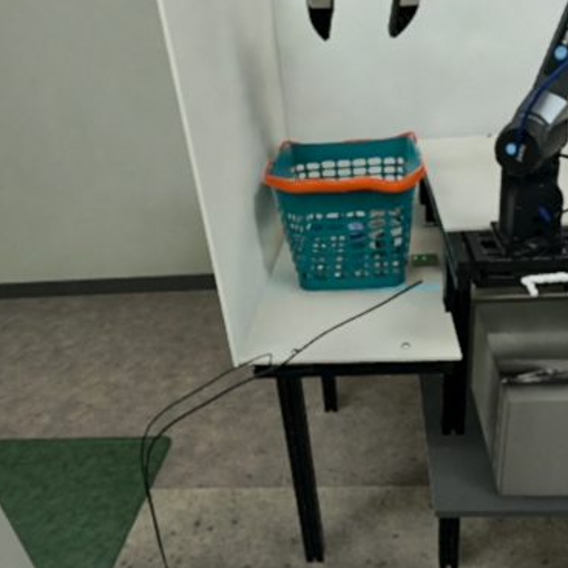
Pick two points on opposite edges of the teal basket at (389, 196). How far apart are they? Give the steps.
Actual size ≈ 21.6 cm
Edge pixels: (281, 218), (411, 208)
Size in the image = √((411 − 281)² + (218 − 208)²) = 130 px
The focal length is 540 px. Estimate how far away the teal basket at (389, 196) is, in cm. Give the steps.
Distance = focal length × actual size / size in the image = 540 × 21.6 / 130 = 89.7 cm
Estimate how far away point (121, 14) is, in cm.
195.8
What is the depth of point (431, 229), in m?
1.18
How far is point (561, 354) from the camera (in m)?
0.84
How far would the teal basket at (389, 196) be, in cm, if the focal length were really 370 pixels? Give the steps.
Distance = focal length × actual size / size in the image = 370 × 21.6 / 130 = 61.5 cm
